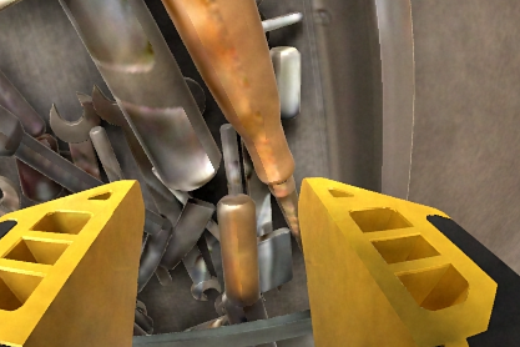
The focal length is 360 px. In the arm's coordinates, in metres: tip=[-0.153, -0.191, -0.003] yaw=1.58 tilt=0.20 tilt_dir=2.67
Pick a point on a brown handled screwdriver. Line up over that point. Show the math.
Brown handled screwdriver: at (210, 8)
Spot straight below the gripper: (210, 141)
Error right in the picture ≈ 0.000 m
Error up in the picture ≈ 0.047 m
Picture right, in the arm's axes = (cos(yaw), sin(yaw)) = (cos(1.58), sin(1.58)) = (-0.009, 1.000)
Picture up, in the arm's axes = (-sin(yaw), cos(yaw)) = (-1.000, -0.009)
Move = error right × picture right + error up × picture up = 0.000 × (-0.009, 1.000) + 0.047 × (-1.000, -0.009) = (-0.047, 0.000) m
Goal = tip + move = (-0.153, -0.191) + (-0.047, 0.000) = (-0.200, -0.191) m
Length of the move = √((-0.047)² + 0.000²) = 0.047 m
Lined up before moving (within 0.02 m)? 0.047 ≥ 0.02, so no
